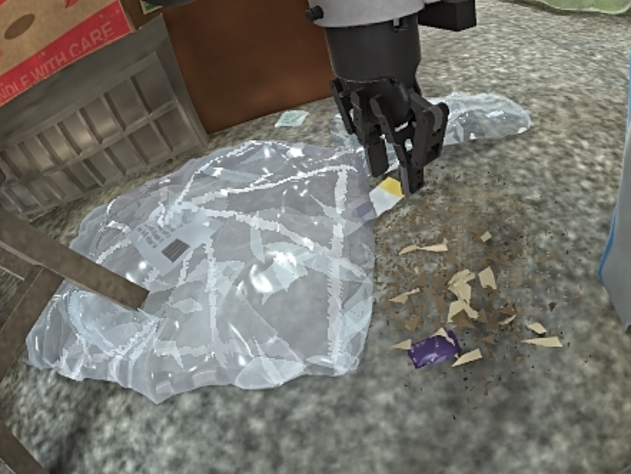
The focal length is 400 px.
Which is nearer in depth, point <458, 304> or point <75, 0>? point <458, 304>
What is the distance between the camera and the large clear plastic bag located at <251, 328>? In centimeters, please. 28.7 centimeters
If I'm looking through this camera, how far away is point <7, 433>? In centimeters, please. 21.7 centimeters
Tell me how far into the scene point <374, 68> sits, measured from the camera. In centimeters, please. 27.6 centimeters
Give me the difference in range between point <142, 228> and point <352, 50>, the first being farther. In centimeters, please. 12.3 centimeters
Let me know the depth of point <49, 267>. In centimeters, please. 27.5 centimeters
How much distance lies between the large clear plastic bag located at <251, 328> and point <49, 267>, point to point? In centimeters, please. 17.5 centimeters
